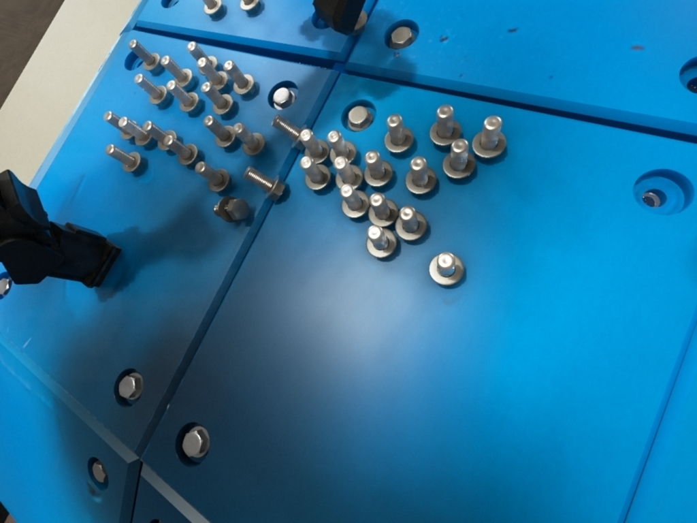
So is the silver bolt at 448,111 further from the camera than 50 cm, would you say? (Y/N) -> N
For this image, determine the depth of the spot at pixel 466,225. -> 34.3 cm
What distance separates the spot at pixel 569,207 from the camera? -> 32.0 cm
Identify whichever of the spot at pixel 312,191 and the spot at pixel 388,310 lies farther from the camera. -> The spot at pixel 312,191
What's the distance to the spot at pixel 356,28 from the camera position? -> 43.0 cm
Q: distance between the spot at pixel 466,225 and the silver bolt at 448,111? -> 11.5 cm
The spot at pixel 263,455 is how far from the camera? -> 34.6 cm
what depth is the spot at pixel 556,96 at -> 34.8 cm
